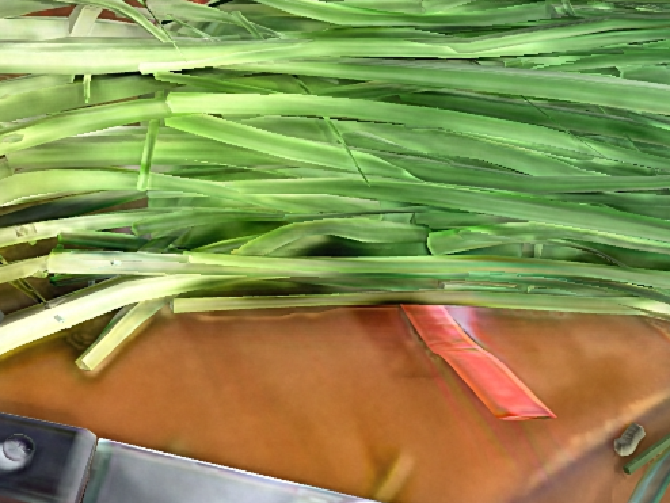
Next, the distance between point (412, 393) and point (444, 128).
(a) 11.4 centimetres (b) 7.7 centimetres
b
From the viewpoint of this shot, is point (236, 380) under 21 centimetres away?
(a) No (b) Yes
a
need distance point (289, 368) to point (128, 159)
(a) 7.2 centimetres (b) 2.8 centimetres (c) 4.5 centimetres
a
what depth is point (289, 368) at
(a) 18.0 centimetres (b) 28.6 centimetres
b
